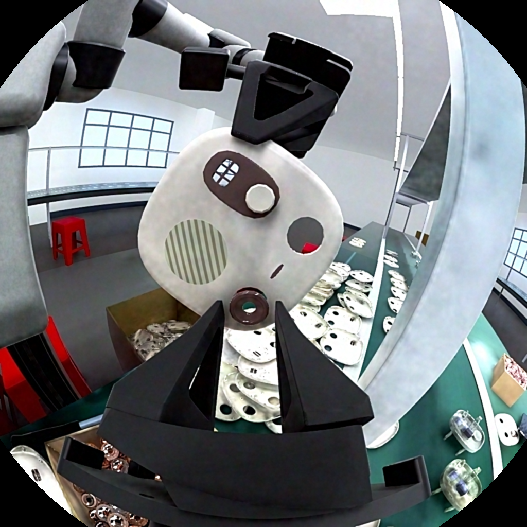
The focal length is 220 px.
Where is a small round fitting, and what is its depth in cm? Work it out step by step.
Location: (238, 314)
Edges: (229, 308), (269, 308)
Span in the image = 269 − 229 = 40 px
Real span ≈ 2.1 cm
Depth = focal length × real span / span in the image = 220 × 2.1 / 40 = 11.6 cm
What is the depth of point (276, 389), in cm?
30.5
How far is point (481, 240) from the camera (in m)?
0.064
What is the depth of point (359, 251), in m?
1.416
